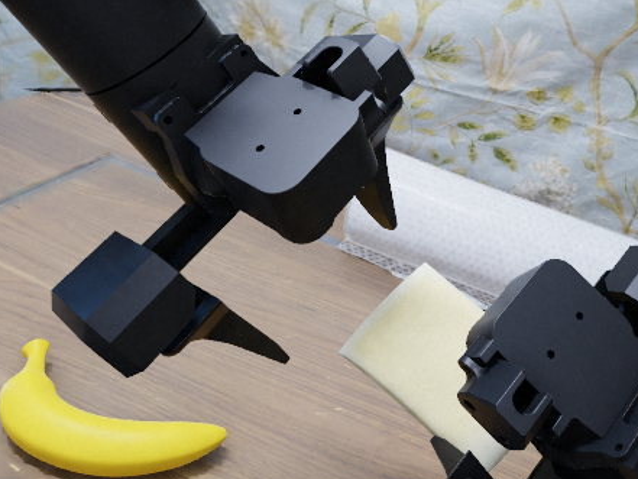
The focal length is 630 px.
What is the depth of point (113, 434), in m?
0.428
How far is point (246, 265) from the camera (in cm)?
69.7
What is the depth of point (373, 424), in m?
0.537
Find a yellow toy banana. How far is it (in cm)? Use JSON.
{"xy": [49, 424], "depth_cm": 42.5}
